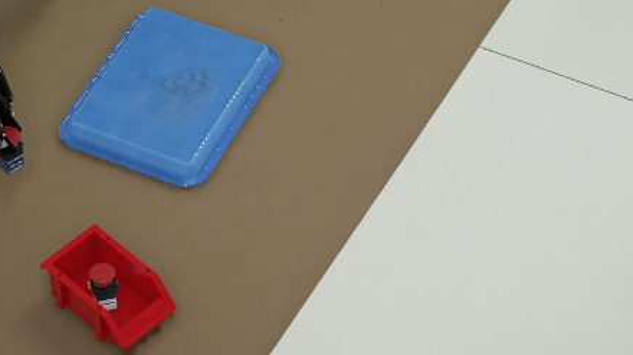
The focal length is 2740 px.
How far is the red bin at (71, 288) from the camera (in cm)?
418.8
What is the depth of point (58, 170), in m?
4.359
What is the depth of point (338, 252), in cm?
423.4
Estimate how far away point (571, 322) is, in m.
4.129
